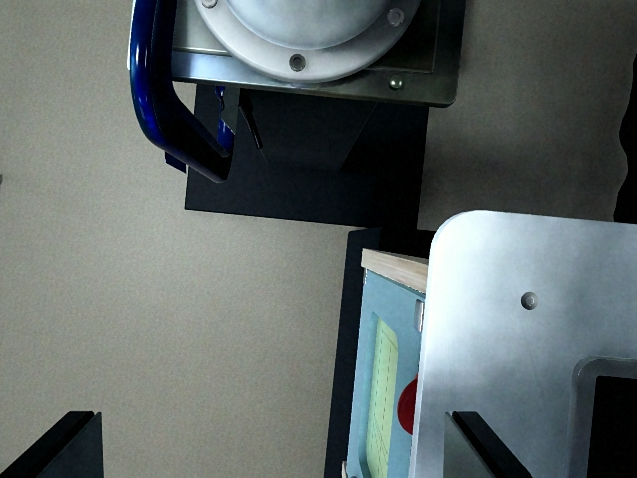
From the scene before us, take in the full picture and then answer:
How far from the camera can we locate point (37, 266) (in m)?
0.972

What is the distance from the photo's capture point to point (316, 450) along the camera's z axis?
99.7 centimetres

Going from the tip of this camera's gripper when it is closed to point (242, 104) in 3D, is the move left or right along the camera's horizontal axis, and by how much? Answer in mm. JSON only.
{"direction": "left", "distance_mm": 66}

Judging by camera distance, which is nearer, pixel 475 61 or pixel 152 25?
pixel 152 25

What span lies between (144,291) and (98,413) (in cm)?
93.7

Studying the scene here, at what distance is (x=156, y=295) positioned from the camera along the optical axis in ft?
3.223

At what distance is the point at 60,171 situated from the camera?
973mm

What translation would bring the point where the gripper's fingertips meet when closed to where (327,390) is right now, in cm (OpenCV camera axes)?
(3.3, 28.4, 86.9)

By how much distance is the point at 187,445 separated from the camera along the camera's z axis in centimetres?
98.6

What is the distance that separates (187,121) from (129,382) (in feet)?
2.870

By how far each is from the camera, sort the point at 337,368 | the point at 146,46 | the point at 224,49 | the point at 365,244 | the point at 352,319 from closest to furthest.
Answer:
the point at 146,46
the point at 224,49
the point at 365,244
the point at 352,319
the point at 337,368

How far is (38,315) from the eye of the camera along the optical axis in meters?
0.973

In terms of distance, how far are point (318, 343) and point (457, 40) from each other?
2.728ft

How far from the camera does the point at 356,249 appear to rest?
810mm

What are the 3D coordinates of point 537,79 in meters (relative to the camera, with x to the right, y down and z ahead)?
(0.488, -0.356, 1.010)

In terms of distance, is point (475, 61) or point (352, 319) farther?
point (475, 61)

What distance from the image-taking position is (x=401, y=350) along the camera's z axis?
0.330 metres

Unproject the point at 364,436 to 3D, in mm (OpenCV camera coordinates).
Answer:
(49, 212, 477)

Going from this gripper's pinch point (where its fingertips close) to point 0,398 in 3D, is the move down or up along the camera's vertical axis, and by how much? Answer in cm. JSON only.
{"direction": "down", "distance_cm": 30.6}

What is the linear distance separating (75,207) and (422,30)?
95.6cm

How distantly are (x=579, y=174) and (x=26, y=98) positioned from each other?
49.45 inches

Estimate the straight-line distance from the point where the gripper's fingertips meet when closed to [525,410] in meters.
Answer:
0.124

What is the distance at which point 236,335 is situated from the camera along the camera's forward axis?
0.989 m

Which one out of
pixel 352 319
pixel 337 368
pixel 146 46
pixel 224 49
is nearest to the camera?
pixel 146 46

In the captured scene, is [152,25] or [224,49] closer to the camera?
[152,25]

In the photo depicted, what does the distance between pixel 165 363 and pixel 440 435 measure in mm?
906

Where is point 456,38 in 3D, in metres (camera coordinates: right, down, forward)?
(0.074, -0.108, 0.241)
